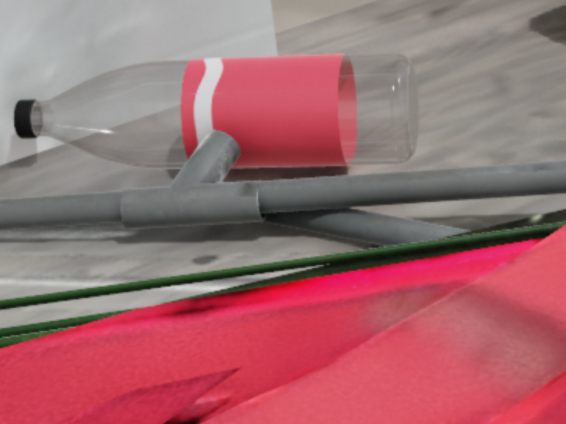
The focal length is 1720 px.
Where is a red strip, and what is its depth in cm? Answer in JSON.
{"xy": [480, 364], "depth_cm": 59.1}
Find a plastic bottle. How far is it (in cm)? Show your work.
Pixel: (165, 125)
Endpoints: (30, 118), (418, 107)
Apparent span = √((418 - 30)² + (118 - 107)²) = 388 px
Physical span ≈ 30.5 cm
Distance = focal length × physical span / apparent span = 1720 × 30.5 / 388 = 135.2 cm
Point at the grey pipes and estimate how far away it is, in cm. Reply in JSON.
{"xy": [172, 206], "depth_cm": 120.8}
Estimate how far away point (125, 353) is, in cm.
62.7
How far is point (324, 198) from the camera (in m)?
1.188
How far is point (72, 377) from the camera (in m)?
0.617
